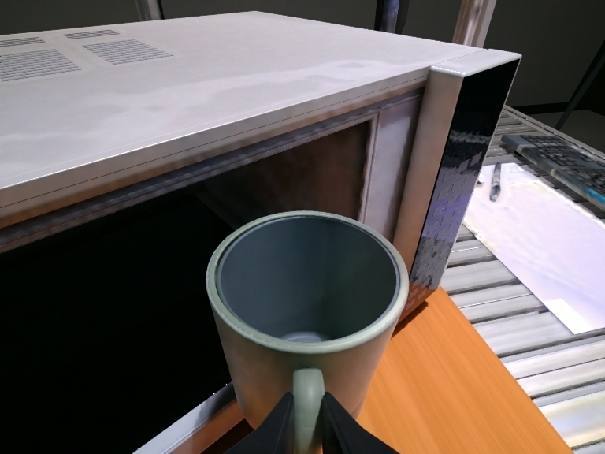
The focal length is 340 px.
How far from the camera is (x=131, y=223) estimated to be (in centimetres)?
42.4

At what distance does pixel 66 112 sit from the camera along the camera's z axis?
0.474ft

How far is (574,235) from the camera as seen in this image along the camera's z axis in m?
0.500

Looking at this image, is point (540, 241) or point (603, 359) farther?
point (540, 241)

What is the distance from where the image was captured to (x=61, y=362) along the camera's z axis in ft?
0.913

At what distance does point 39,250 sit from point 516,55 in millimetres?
486

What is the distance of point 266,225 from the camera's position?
16.7 cm

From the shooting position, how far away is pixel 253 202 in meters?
0.385

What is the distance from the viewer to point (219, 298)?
12.7 cm

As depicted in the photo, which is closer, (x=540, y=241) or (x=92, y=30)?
(x=92, y=30)

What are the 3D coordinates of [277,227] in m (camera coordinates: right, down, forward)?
(-0.012, 0.000, 0.171)

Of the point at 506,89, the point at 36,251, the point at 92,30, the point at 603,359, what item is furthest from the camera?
the point at 36,251

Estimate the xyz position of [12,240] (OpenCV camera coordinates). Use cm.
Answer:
(-9.3, 0.4, 11.0)

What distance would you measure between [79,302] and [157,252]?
8.7 centimetres

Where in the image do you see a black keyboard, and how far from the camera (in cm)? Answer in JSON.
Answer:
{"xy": [570, 162], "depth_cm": 63.1}

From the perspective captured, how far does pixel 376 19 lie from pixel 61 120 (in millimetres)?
736

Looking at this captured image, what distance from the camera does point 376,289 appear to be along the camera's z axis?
0.543 feet

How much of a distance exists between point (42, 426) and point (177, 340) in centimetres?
10.2
